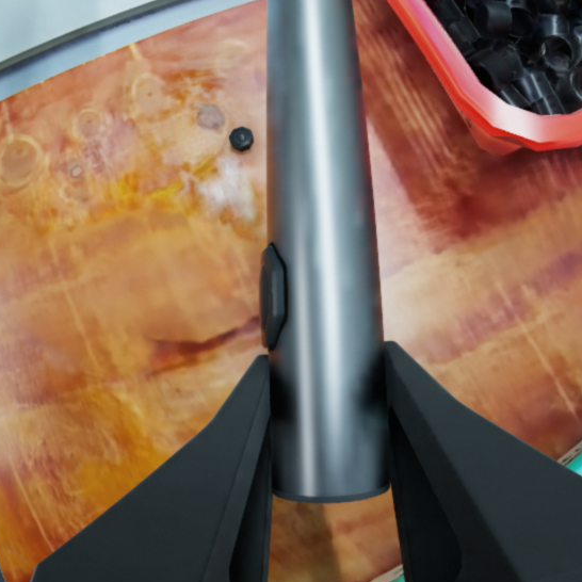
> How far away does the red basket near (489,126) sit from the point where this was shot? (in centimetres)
19.9
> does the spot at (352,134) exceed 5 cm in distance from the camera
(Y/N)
Y.
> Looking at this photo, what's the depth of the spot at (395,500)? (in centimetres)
10.0
